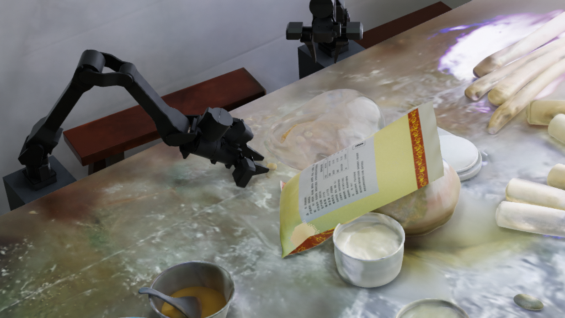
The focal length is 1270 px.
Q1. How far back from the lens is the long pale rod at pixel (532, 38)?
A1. 3.43 m

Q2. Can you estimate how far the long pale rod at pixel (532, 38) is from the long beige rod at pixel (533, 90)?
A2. 0.23 m

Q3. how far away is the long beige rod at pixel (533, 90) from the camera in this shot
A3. 3.26 m

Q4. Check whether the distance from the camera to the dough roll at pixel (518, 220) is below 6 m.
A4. Yep

